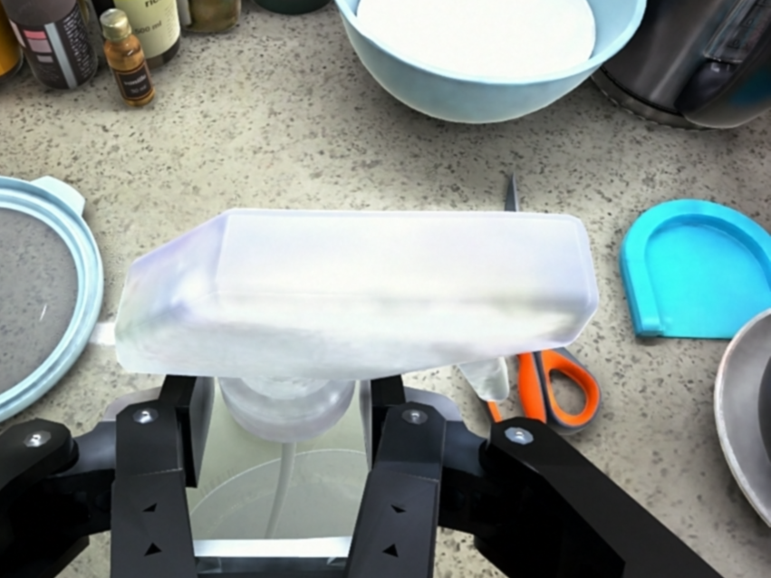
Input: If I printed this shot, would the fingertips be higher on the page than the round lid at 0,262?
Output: no
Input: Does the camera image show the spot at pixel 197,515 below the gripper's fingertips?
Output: yes
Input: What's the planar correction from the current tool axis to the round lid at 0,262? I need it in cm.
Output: left by 20.4, down by 8.4
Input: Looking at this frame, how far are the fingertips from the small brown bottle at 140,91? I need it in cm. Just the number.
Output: 40.2
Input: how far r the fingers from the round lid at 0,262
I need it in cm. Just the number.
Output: 35.3
